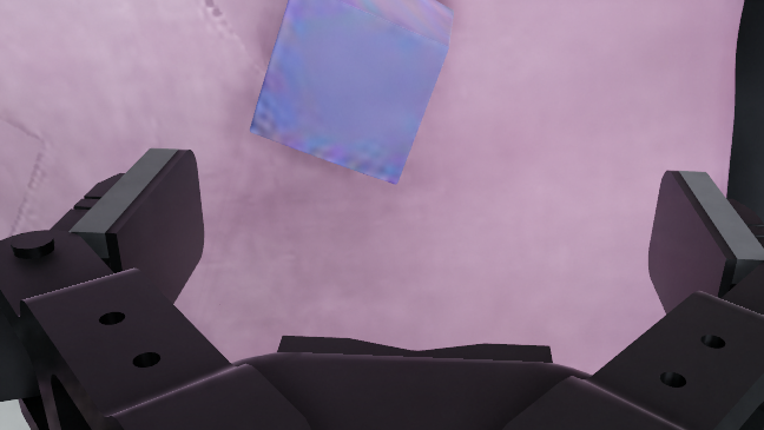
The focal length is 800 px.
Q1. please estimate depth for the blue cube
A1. roughly 32.8 centimetres

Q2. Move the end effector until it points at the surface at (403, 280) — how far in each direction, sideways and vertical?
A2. left 2.5 centimetres and down 16.8 centimetres

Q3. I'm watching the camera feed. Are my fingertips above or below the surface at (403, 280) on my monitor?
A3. above

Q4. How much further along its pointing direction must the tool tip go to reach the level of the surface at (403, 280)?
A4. roughly 26.1 centimetres

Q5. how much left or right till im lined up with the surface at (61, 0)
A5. left 18.7 centimetres

